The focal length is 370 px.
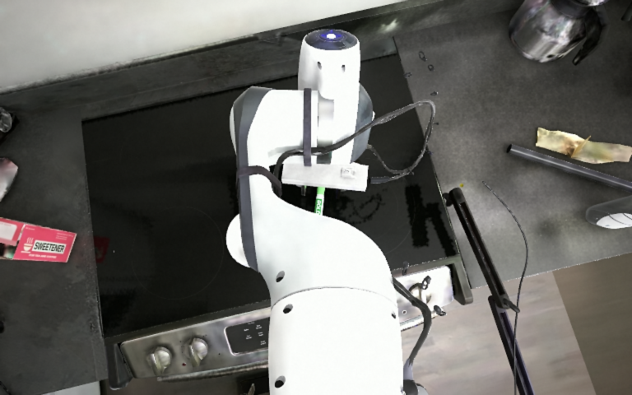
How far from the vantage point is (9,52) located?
0.719 metres

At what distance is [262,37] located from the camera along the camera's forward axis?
0.820 meters

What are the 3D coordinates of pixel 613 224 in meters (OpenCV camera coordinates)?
(0.619, 0.056, 0.761)

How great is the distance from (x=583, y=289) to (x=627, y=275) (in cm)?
22.2

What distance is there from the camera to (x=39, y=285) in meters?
0.812

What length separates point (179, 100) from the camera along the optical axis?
89.3 cm

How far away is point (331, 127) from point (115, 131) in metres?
0.668

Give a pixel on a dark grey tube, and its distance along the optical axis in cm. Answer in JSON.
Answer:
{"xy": [527, 155], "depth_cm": 83.2}

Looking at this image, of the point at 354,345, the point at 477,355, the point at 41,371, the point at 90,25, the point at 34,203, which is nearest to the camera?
the point at 354,345

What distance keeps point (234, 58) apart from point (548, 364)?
1787mm

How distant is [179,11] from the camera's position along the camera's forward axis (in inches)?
28.29

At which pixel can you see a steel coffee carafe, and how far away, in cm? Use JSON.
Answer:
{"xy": [558, 31], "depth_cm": 81.1}

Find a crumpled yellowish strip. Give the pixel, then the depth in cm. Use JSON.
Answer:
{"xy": [544, 138], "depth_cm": 84.9}

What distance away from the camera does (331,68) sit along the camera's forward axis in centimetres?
45.4

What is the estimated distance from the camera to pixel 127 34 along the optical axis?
0.745 m

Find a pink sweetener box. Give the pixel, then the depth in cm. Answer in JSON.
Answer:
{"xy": [60, 241], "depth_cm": 78.7}

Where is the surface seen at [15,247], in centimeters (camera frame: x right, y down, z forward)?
(-55.9, 9.3, 68.0)

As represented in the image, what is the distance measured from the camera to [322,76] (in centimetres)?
45.6

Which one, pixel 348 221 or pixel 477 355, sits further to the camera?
pixel 477 355

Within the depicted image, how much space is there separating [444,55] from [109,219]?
0.891 m

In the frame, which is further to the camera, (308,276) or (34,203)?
(34,203)

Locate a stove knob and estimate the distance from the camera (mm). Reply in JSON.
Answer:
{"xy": [197, 346], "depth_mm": 774}
